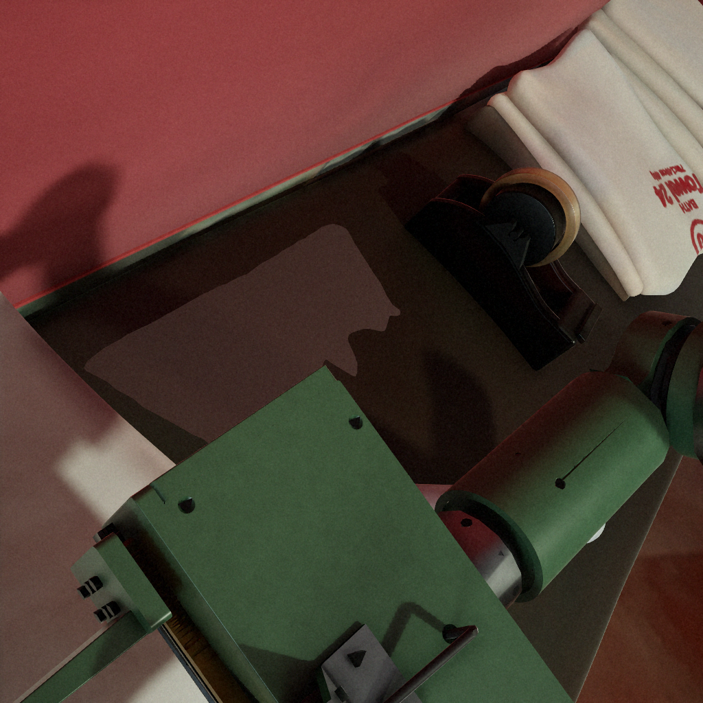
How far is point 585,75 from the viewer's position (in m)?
1.171

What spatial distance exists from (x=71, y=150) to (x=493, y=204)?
47.9 centimetres

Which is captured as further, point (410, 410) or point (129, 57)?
point (410, 410)

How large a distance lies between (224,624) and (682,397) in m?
0.183

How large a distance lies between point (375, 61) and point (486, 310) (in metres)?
0.281

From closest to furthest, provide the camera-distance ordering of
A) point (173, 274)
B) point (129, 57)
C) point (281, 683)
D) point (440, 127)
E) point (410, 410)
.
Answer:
point (281, 683) < point (129, 57) < point (173, 274) < point (410, 410) < point (440, 127)

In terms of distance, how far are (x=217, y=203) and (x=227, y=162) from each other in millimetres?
86

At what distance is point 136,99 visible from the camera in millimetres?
435

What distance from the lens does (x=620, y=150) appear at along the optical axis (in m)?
1.102

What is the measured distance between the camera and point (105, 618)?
250 millimetres

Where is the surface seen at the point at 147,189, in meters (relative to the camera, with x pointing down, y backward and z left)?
(-0.100, -0.561, 0.126)

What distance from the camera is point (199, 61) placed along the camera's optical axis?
450 millimetres

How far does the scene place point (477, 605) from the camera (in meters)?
0.259

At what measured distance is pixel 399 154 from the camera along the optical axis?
0.962m

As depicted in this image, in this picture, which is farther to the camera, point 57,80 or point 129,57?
point 129,57

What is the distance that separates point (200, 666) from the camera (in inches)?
9.33

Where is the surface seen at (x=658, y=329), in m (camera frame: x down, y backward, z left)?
(-0.008, -0.336, -0.114)
